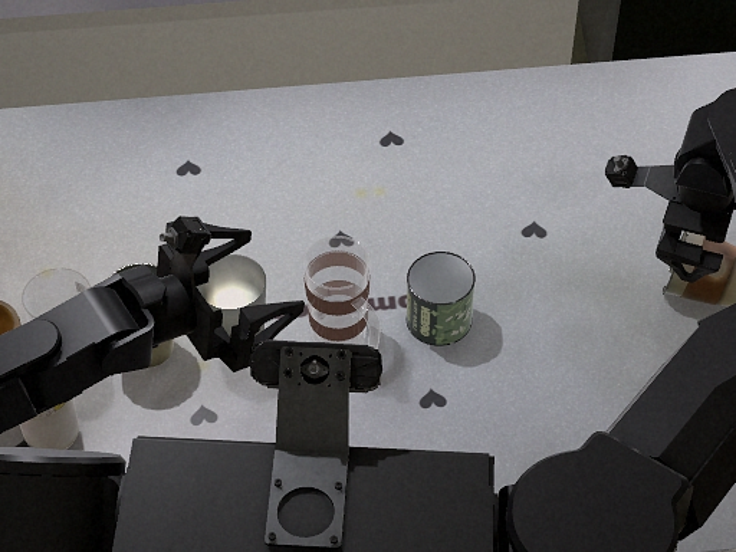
Can you estimate how wide the green tin can seen at x=430, y=314 actually is? -> 0.07 meters
Please report the distance between the lens and the clear mug seen at x=325, y=275. -> 1.80 meters
Give me a length estimate for the green tin can seen at x=430, y=314. -> 0.10 meters
